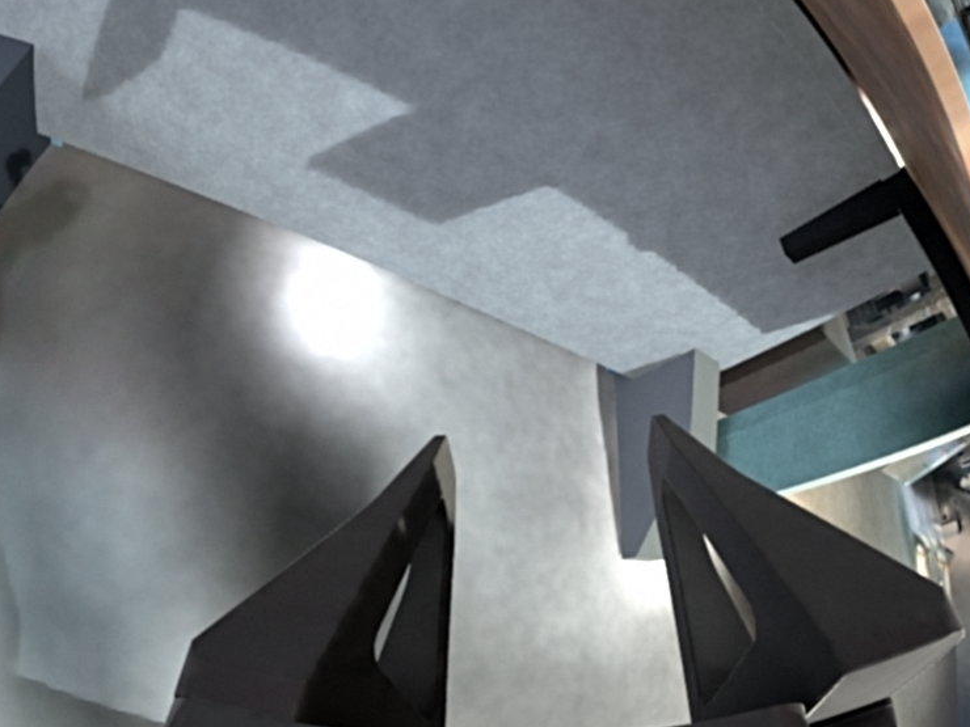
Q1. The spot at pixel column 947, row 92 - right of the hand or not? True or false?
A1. True.

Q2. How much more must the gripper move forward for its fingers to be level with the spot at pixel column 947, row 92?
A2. About 152 millimetres.

